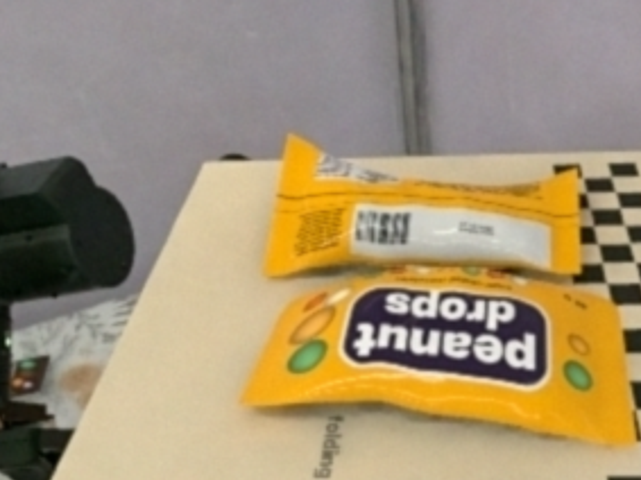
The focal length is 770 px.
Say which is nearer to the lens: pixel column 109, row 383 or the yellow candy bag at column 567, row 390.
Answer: The yellow candy bag at column 567, row 390
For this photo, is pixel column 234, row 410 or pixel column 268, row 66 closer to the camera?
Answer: Pixel column 234, row 410
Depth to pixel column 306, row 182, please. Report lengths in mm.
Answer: 321mm
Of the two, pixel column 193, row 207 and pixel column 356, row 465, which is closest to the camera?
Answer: Pixel column 356, row 465
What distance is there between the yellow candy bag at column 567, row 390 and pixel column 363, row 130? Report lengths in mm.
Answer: 870mm
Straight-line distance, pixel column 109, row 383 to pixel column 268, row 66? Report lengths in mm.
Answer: 755mm
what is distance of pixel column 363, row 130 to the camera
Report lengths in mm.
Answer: 1077mm
